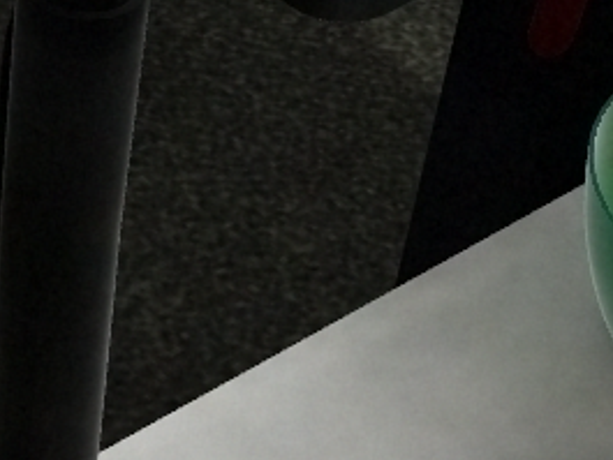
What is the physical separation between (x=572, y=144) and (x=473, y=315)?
35.3cm

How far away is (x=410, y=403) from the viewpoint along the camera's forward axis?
2.696 feet

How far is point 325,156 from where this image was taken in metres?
1.882

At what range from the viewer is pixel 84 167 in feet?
1.730

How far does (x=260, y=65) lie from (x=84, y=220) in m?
1.421

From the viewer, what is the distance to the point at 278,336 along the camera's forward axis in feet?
5.658

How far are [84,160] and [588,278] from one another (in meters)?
0.392

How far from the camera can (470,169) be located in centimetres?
121.6

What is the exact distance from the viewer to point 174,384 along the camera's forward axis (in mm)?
1673

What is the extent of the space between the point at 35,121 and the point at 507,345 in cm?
36.4

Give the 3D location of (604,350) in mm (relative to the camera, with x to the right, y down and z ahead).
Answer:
(110, 45, 856)

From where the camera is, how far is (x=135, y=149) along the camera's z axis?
6.085 feet

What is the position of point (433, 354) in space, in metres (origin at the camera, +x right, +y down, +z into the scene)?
(0.046, 0.046, 0.841)

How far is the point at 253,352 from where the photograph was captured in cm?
170.9

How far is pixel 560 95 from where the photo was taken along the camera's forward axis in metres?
1.152

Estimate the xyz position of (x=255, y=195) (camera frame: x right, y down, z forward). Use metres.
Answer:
(-0.041, -0.028, 1.835)

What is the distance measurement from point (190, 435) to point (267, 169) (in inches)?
42.16
